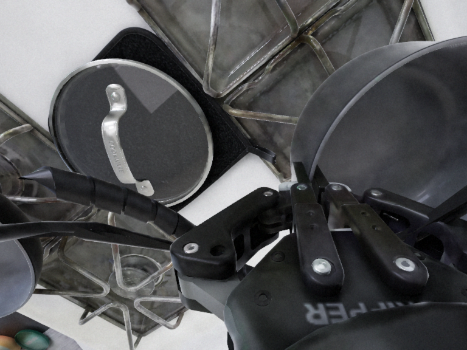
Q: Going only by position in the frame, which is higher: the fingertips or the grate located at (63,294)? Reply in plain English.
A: The fingertips are higher in the frame.
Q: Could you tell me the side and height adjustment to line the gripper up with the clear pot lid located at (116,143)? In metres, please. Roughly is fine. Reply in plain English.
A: In the plane perpendicular to the gripper's axis, the tool must move to align with the clear pot lid located at (116,143) by 0.16 meters to the left and 0.01 meters up.
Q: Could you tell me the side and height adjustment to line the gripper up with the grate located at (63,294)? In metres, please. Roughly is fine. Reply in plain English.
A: In the plane perpendicular to the gripper's axis, the tool must move to align with the grate located at (63,294) by 0.30 meters to the left and 0.22 meters down.
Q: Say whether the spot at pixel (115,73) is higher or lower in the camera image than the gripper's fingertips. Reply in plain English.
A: In the camera image, the spot at pixel (115,73) appears higher than the gripper's fingertips.
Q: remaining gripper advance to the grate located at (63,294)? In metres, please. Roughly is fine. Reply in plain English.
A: Along the gripper's pointing direction, the grate located at (63,294) lies ahead of the fingertips by 0.08 meters.
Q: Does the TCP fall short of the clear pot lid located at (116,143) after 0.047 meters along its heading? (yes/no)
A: Yes
